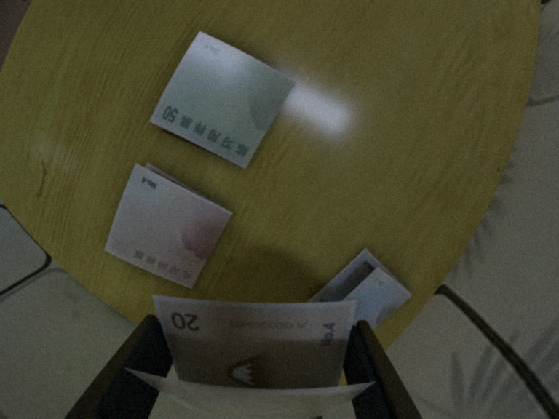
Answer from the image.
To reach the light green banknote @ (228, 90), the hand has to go left.
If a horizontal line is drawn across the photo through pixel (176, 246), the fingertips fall below it.
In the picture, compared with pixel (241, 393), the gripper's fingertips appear higher.
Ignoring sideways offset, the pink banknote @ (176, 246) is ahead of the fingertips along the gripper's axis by 92 millimetres.
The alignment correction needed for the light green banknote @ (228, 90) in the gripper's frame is 23 millimetres left and 107 millimetres up.
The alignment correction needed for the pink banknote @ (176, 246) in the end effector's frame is 65 millimetres left and 2 millimetres up.
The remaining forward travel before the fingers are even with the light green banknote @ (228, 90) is 91 millimetres.
